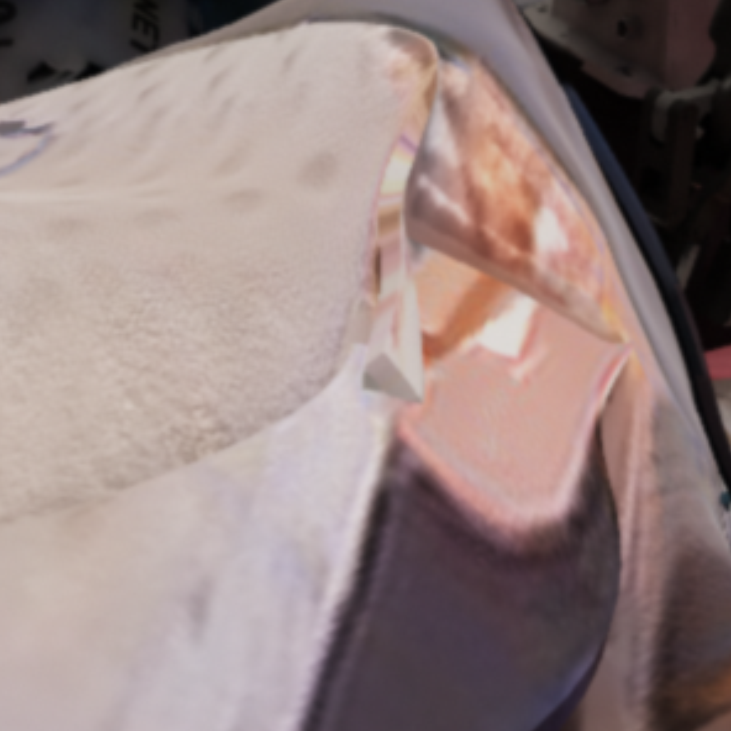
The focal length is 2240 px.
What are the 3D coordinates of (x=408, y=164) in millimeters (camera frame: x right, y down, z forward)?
(11, -52, 584)

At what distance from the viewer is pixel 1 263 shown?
0.531 m

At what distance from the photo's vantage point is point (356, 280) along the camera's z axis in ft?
1.786

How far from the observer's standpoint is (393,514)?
1.523 ft

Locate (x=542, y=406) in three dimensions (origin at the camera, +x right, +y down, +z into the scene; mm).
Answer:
(41, 9, 517)

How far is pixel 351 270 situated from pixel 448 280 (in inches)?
1.43

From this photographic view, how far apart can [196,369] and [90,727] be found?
0.397 feet

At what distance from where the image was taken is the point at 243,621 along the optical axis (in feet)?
1.420

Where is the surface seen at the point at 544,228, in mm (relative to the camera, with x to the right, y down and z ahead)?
(47, -36, 595)

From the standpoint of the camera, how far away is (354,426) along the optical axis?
1.611 ft

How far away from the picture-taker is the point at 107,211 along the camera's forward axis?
22.49 inches

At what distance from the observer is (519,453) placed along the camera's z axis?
0.491 m

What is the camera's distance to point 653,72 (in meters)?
1.466

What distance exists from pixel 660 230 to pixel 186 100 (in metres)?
0.433

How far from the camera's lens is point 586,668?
16.93 inches
